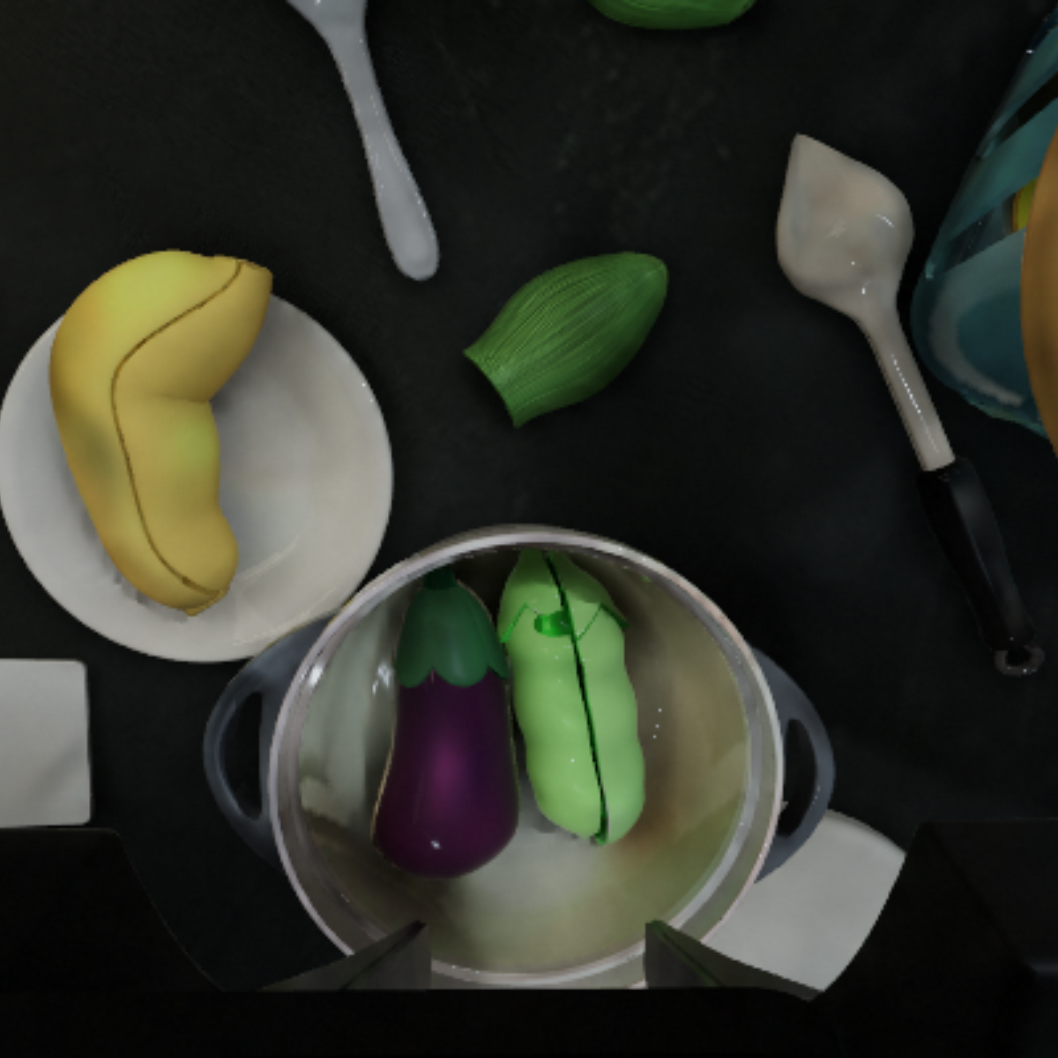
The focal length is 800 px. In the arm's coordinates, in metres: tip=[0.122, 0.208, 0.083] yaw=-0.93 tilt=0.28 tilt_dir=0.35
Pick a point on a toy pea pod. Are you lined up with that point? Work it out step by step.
Toy pea pod: at (567, 638)
Where the gripper would land: (515, 767)
Offset right in the image ≈ 0.014 m
Offset up in the image ≈ 0.038 m
Image right, in the arm's axes = (cos(yaw), sin(yaw)) = (cos(-0.93), sin(-0.93)) = (0.598, -0.802)
Image up, in the arm's axes = (-sin(yaw), cos(yaw)) = (0.802, 0.598)
Move = offset right × image right + offset up × image up = 0.014 × (0.598, -0.802) + 0.038 × (0.802, 0.598) = (0.039, 0.011) m
Goal = tip + move = (0.122, 0.208) + (0.039, 0.011) = (0.161, 0.219) m
Distance to move = √(0.039² + 0.011²) = 0.041 m
Lined up (within 0.02 m)? 0.041 ≥ 0.02, so no
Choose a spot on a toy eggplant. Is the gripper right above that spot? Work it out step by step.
Toy eggplant: at (472, 760)
Where the gripper would land: (515, 767)
Offset right in the image ≈ -0.012 m
Offset up in the image ≈ 0.009 m
Image right, in the arm's axes = (cos(yaw), sin(yaw)) = (cos(-0.93), sin(-0.93)) = (0.598, -0.802)
Image up, in the arm's axes = (-sin(yaw), cos(yaw)) = (0.802, 0.598)
Move = offset right × image right + offset up × image up = -0.012 × (0.598, -0.802) + 0.009 × (0.802, 0.598) = (0.000, 0.015) m
Goal = tip + move = (0.122, 0.208) + (0.000, 0.015) = (0.122, 0.223) m
Distance to move = √(0.000² + 0.015²) = 0.015 m
Lined up (within 0.02 m)? 0.015 < 0.02, so yes
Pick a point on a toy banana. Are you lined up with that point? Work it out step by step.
Toy banana: at (165, 363)
Where the gripper would land: (515, 767)
Offset right in the image ≈ -0.078 m
Offset up in the image ≈ 0.108 m
Image right, in the arm's axes = (cos(yaw), sin(yaw)) = (cos(-0.93), sin(-0.93)) = (0.598, -0.802)
Image up, in the arm's axes = (-sin(yaw), cos(yaw)) = (0.802, 0.598)
Move = offset right × image right + offset up × image up = -0.078 × (0.598, -0.802) + 0.108 × (0.802, 0.598) = (0.040, 0.127) m
Goal = tip + move = (0.122, 0.208) + (0.040, 0.127) = (0.162, 0.335) m
Distance to move = √(0.040² + 0.127²) = 0.133 m
Lined up (within 0.02 m)? 0.133 ≥ 0.02, so no
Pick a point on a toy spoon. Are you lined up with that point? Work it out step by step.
Toy spoon: at (858, 220)
Where the gripper would land: (515, 767)
Offset right in the image ≈ 0.092 m
Offset up in the image ≈ 0.145 m
Image right, in the arm's axes = (cos(yaw), sin(yaw)) = (cos(-0.93), sin(-0.93)) = (0.598, -0.802)
Image up, in the arm's axes = (-sin(yaw), cos(yaw)) = (0.802, 0.598)
Move = offset right × image right + offset up × image up = 0.092 × (0.598, -0.802) + 0.145 × (0.802, 0.598) = (0.171, 0.013) m
Goal = tip + move = (0.122, 0.208) + (0.171, 0.013) = (0.293, 0.221) m
Distance to move = √(0.171² + 0.013²) = 0.171 m
Lined up (within 0.02 m)? 0.171 ≥ 0.02, so no
